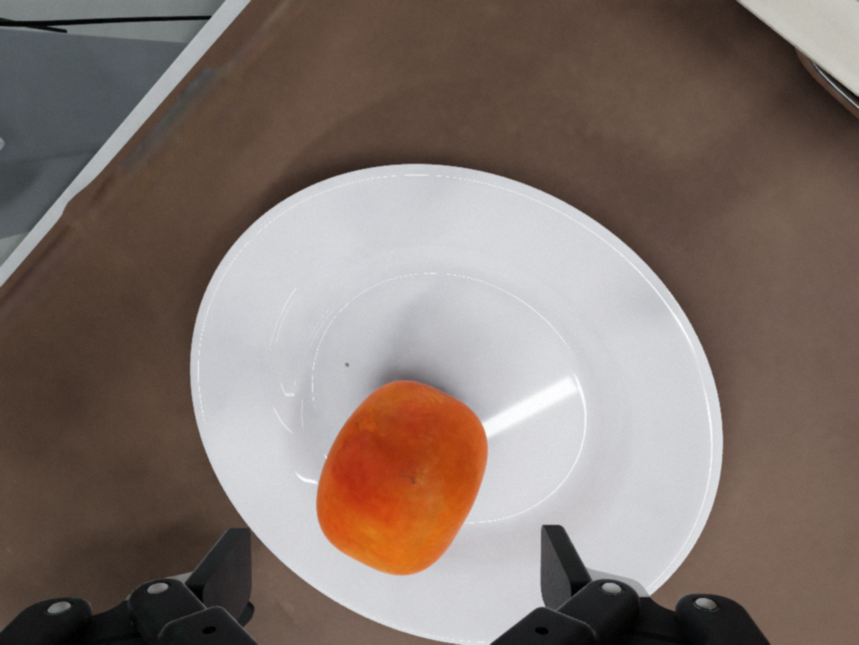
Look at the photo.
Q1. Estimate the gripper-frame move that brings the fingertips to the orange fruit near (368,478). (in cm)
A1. left: 1.2 centimetres / up: 1.1 centimetres / forward: 2.4 centimetres

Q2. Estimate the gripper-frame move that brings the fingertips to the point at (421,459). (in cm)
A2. right: 0.7 centimetres / up: 1.8 centimetres / forward: 2.5 centimetres

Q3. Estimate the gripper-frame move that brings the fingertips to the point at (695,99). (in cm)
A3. right: 10.2 centimetres / up: 14.4 centimetres / forward: 2.9 centimetres

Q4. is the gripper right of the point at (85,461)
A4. yes

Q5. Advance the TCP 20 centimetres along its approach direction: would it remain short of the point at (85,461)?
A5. no

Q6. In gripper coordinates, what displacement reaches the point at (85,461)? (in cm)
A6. left: 19.8 centimetres / down: 2.8 centimetres / forward: 17.3 centimetres

